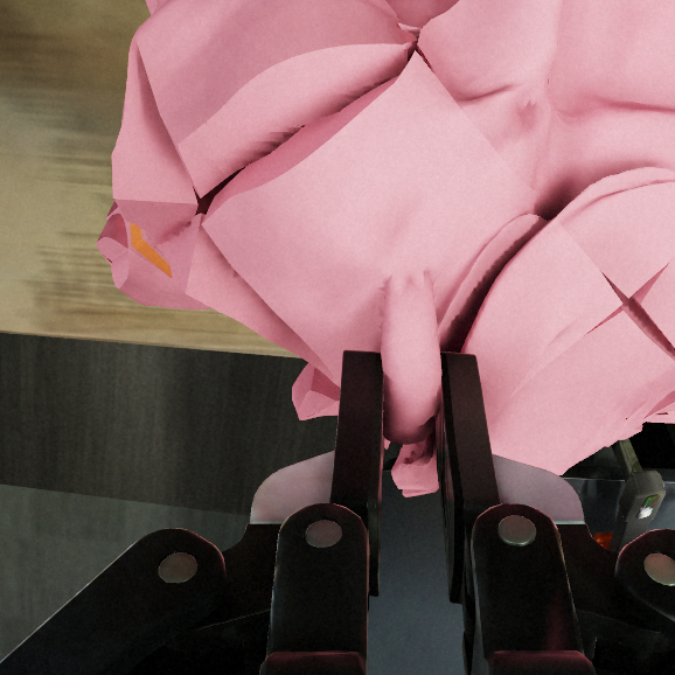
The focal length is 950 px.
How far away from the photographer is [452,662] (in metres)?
0.72

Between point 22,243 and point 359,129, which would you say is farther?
point 22,243

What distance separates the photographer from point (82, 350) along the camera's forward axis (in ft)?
4.76

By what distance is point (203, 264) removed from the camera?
0.613 feet

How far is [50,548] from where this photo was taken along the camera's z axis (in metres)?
1.65

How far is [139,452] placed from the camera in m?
1.54

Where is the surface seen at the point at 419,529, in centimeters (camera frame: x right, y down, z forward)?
(5.7, 13.3, 65.4)

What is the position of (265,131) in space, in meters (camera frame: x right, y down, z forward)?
(-0.013, -0.037, 0.169)

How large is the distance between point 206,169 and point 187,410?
1347 mm

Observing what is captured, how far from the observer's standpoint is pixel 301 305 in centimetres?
17.7

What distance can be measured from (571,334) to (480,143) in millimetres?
41

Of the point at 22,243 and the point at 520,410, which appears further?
the point at 22,243

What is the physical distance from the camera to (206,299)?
0.19 metres

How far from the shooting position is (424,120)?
15.4 centimetres

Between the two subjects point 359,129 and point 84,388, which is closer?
point 359,129

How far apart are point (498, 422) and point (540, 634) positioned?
7.3 centimetres

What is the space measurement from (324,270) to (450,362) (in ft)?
0.09
